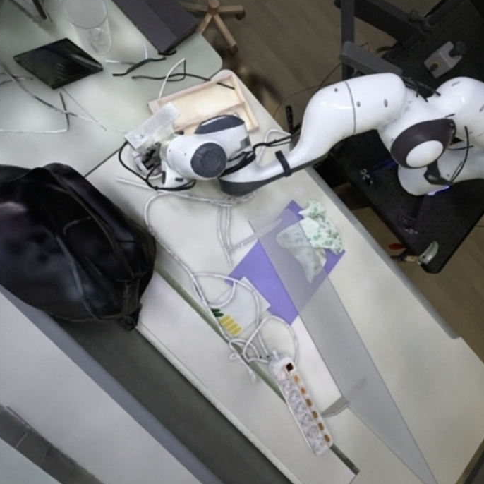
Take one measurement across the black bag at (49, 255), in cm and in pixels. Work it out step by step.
True span: about 24.2 cm
Edges: (34, 307), (76, 170)
Span in the image = sqrt((76 - 34)^2 + (307 - 170)^2) = 143 px
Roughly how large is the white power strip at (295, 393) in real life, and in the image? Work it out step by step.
True span: about 34.8 cm
Edges: (273, 349), (325, 451)
Span in the image = sqrt((325 - 273)^2 + (451 - 349)^2) = 114 px
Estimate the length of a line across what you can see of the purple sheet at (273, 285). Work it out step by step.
True span: about 21.6 cm
Edges: (243, 258), (292, 302)
Span in the image = sqrt((292 - 243)^2 + (302 - 258)^2) = 66 px
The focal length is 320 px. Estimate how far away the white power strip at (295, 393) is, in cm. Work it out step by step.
Depth = focal length * true span / span in the image = 320 * 34.8 / 114 = 97.7 cm
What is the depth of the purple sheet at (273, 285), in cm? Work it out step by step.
Depth = focal length * true span / span in the image = 320 * 21.6 / 66 = 104.7 cm
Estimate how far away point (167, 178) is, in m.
0.72
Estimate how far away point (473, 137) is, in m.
0.68
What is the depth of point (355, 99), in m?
0.60
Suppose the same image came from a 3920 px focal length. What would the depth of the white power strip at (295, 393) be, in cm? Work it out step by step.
Depth = focal length * true span / span in the image = 3920 * 34.8 / 114 = 1196.6 cm
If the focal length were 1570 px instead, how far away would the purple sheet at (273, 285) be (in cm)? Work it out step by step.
Depth = focal length * true span / span in the image = 1570 * 21.6 / 66 = 513.8 cm
